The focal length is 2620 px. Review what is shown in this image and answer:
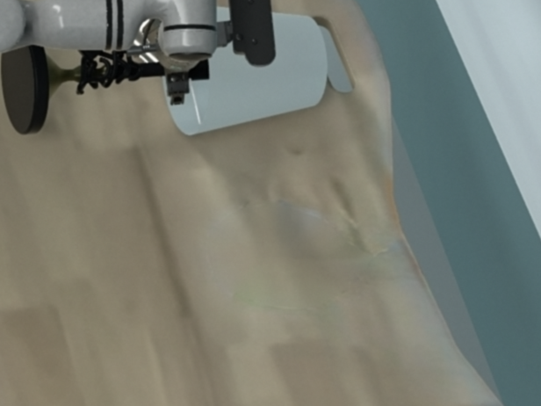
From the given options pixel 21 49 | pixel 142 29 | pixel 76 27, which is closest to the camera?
pixel 76 27

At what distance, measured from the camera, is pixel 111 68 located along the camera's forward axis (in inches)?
122.88

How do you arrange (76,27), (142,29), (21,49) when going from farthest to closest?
(142,29) → (21,49) → (76,27)

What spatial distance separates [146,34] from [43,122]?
6.72 inches

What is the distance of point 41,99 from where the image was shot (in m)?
3.029

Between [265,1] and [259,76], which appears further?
[259,76]

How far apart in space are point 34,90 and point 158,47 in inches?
8.21

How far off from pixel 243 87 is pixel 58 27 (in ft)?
1.431

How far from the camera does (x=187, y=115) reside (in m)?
3.215

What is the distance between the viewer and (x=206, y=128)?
3142 mm

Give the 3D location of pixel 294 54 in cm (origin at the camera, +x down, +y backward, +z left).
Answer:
(-17.8, -315.2, -2.9)

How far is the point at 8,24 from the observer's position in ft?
8.792

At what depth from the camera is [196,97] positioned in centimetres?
323.4

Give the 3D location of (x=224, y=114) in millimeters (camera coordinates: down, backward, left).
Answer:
(-105, -3127, 55)

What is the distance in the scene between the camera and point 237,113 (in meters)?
3.139

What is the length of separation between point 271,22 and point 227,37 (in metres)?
0.052

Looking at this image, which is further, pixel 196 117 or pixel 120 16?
pixel 196 117

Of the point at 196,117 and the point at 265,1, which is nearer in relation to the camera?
the point at 265,1

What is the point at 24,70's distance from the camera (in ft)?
10.020

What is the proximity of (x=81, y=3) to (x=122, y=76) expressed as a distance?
388mm

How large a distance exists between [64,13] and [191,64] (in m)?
0.226

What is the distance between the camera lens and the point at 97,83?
312.2 cm

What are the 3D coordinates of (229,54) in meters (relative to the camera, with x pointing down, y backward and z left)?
(-0.176, -3.101, 0.048)
